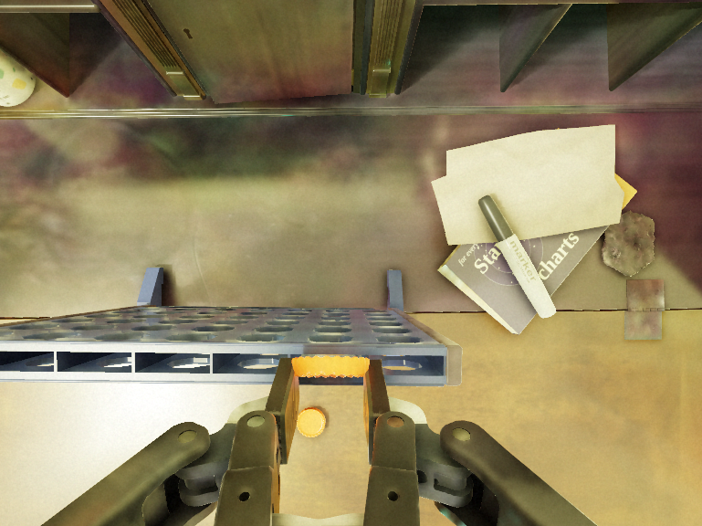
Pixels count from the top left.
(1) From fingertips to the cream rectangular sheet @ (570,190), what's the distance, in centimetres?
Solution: 35.4 centimetres
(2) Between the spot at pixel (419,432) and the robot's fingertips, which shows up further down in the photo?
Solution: the spot at pixel (419,432)
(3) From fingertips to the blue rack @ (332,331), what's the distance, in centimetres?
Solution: 7.2 centimetres
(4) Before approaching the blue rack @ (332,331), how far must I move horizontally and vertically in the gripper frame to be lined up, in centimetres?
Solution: 0.2 centimetres to the left, then 1.4 centimetres down
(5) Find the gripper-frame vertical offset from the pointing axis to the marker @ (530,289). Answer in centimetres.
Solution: 3.7 centimetres down
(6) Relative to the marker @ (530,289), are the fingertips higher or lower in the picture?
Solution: lower
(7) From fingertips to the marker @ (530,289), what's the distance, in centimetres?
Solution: 28.7 centimetres
